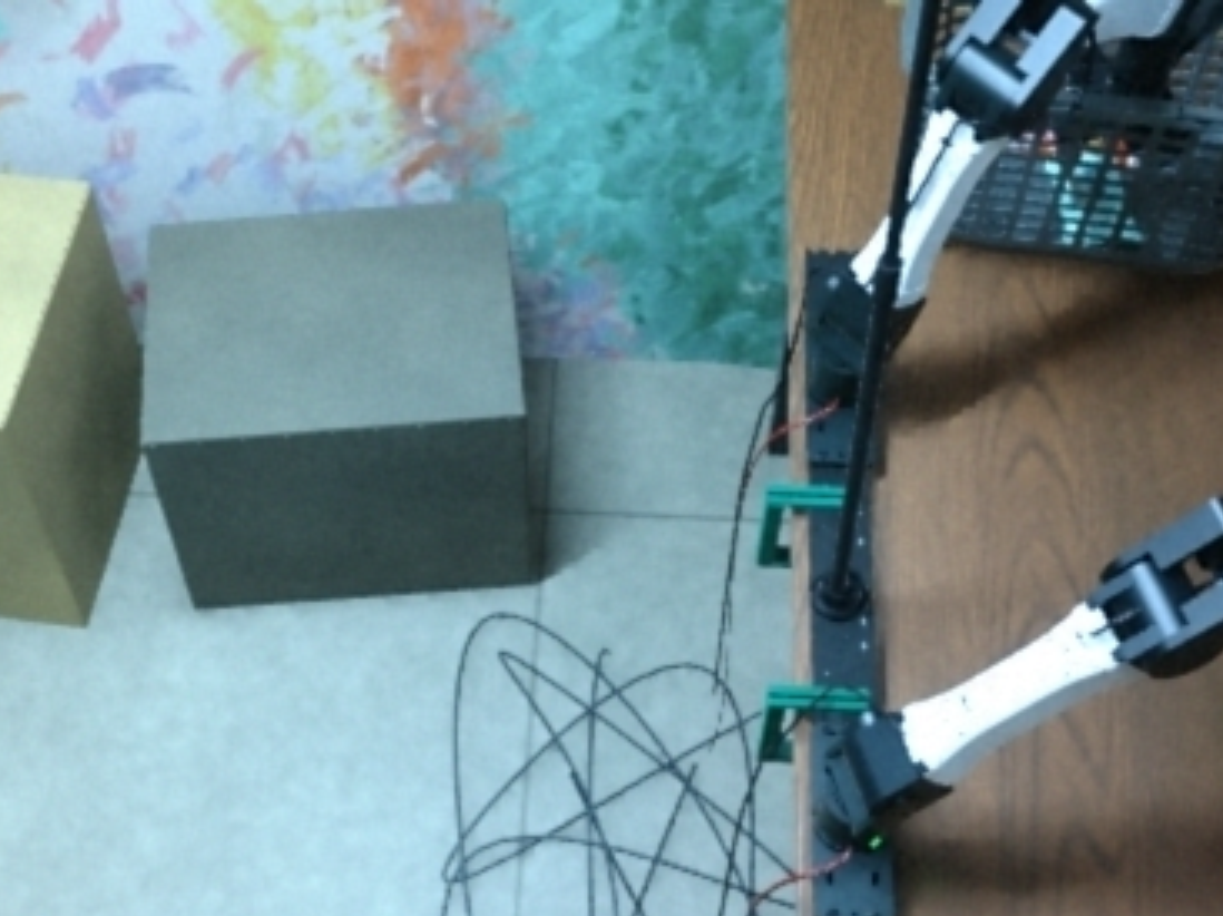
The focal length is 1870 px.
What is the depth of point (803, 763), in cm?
176.7
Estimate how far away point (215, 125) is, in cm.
260.6
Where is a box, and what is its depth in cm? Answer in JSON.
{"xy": [332, 406], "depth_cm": 242.0}
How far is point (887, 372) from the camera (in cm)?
200.0
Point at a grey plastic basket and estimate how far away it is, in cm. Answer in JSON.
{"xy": [1201, 242], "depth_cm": 203.4}
